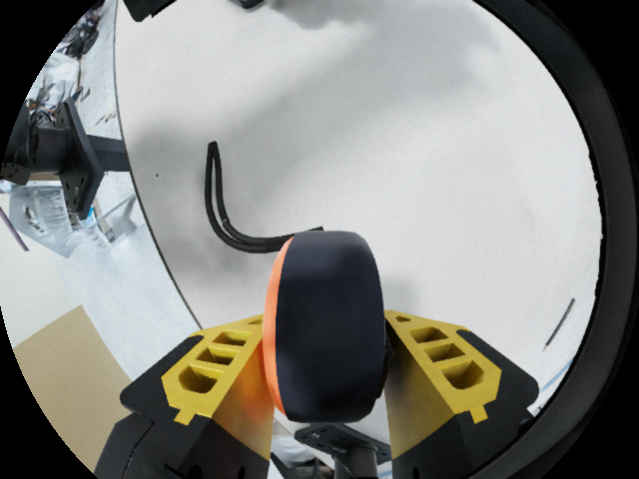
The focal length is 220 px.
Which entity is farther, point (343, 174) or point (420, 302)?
point (420, 302)

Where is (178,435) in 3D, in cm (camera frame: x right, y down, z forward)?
(-2.5, 3.5, 2.3)

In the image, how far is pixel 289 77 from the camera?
0.15 meters

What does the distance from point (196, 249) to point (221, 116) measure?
123 mm

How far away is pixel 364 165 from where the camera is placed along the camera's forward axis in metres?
0.17

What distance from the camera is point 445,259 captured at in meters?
0.18

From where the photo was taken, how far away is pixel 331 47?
147 millimetres

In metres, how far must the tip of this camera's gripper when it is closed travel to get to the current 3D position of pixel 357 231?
0.10

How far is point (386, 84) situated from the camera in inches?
6.04

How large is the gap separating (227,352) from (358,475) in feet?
1.00

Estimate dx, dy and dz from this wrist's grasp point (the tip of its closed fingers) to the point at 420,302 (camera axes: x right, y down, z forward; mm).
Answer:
(92, 25, 100)

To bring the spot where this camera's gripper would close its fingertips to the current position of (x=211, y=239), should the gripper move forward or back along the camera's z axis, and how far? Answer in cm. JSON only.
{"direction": "forward", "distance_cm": 9.2}

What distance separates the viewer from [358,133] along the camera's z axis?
0.538 ft

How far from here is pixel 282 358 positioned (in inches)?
2.10

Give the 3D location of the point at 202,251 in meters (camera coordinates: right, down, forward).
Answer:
(-0.108, 0.011, 0.187)

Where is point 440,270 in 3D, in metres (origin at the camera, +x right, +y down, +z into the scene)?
(0.112, 0.029, 0.186)

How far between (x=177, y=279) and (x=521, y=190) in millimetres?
372

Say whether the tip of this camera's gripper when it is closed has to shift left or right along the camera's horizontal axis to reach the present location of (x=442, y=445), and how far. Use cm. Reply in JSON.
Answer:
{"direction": "right", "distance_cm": 2.3}

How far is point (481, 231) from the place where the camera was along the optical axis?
177 mm

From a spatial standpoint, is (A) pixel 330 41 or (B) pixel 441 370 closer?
(B) pixel 441 370

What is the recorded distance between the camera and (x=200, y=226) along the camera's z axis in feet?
0.60

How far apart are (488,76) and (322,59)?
17.5cm

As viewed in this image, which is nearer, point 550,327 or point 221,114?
point 221,114

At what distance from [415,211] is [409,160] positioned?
0.140 ft

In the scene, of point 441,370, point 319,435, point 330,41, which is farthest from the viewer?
point 319,435

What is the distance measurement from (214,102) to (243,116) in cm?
3.5

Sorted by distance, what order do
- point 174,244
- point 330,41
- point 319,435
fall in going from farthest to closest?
point 319,435
point 174,244
point 330,41
